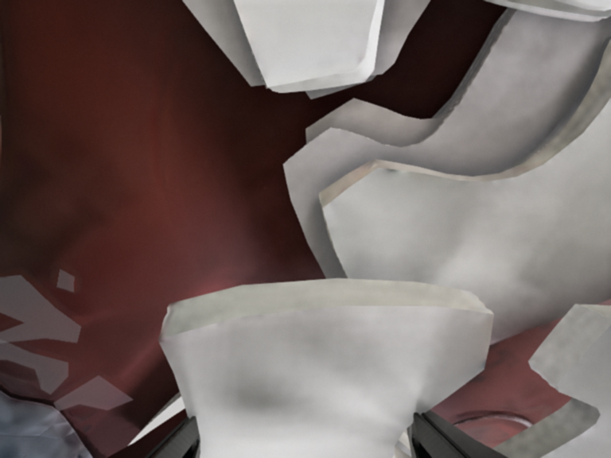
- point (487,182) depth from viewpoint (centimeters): 11
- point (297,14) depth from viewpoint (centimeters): 9
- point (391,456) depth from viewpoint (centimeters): 12
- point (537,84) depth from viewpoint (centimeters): 11
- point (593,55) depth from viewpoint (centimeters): 11
